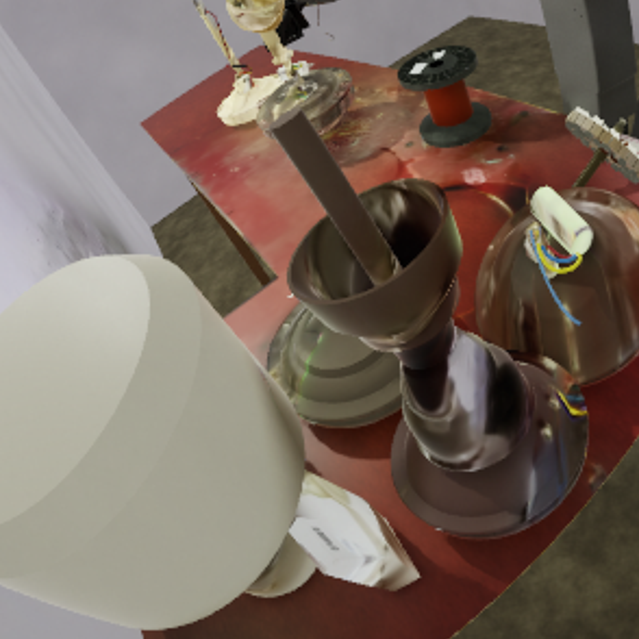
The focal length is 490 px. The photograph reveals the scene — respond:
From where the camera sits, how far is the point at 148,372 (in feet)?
0.742

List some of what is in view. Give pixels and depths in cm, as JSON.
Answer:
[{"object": "brown fan motor", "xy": [607, 246], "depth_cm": 42.6}, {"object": "grey fan motor", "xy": [314, 96], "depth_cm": 87.9}, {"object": "wire spool", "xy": [442, 120], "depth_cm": 81.7}, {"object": "off-white rounded cylinder", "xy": [177, 427], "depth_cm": 21.9}, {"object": "white printed box", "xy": [348, 540], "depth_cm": 34.9}, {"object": "grey round metal rotor", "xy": [600, 140], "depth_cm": 53.0}]

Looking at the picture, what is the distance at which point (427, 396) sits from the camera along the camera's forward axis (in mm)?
355

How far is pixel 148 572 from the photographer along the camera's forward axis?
0.739ft

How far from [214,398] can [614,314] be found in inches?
14.60

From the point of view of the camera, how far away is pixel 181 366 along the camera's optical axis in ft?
0.772

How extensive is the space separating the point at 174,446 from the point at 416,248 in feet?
0.693

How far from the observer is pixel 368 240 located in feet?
0.947

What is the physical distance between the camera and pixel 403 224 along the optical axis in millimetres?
336

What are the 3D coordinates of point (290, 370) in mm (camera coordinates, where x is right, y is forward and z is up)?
(-34, 577, -60)

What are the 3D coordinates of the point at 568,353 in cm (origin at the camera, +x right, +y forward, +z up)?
(24.1, 44.0, -3.9)

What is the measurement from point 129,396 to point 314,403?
0.348 metres

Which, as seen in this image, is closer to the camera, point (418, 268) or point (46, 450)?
point (46, 450)

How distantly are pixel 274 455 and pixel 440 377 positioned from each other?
0.128 m

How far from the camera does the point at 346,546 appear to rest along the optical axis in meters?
0.338

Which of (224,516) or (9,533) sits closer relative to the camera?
(9,533)

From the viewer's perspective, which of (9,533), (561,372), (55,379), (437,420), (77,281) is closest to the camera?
(9,533)

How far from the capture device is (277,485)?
0.294 m
